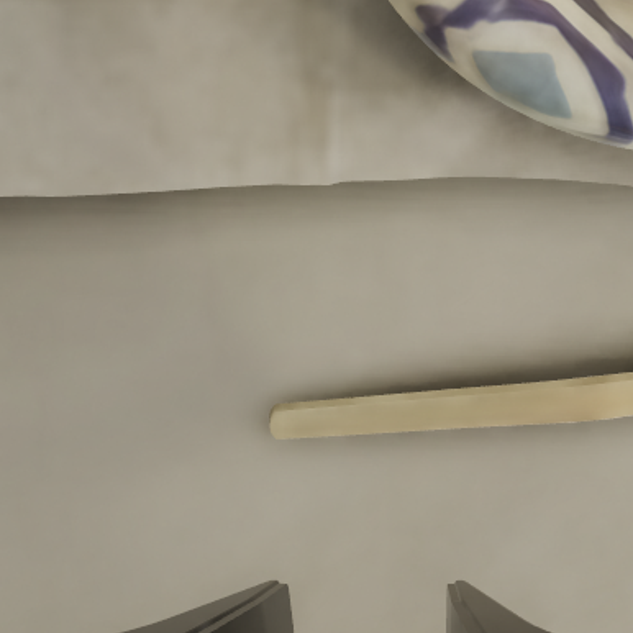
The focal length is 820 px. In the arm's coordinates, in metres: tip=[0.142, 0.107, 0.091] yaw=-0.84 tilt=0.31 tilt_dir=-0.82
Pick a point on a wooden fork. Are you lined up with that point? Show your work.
Wooden fork: pixel (566, 399)
Where the gripper would land: (287, 352)
Gap right in the picture ~ 0.061 m
Gap up in the picture ~ -0.019 m
Picture right, in the arm's axes = (cos(yaw), sin(yaw)) = (cos(-0.84), sin(-0.84)) = (0.667, -0.745)
Picture up, in the arm's axes = (-sin(yaw), cos(yaw)) = (0.745, 0.667)
Move = gap right * picture right + gap up * picture up = 0.061 * (0.667, -0.745) + (-0.019) * (0.745, 0.667) = (0.027, -0.058) m
Goal = tip + move = (0.142, 0.107) + (0.027, -0.058) = (0.169, 0.049) m
Distance to move = sqrt(0.027**2 + (-0.058)**2) = 0.064 m
Lined up (within 0.02 m)? 0.064 >= 0.02, so no
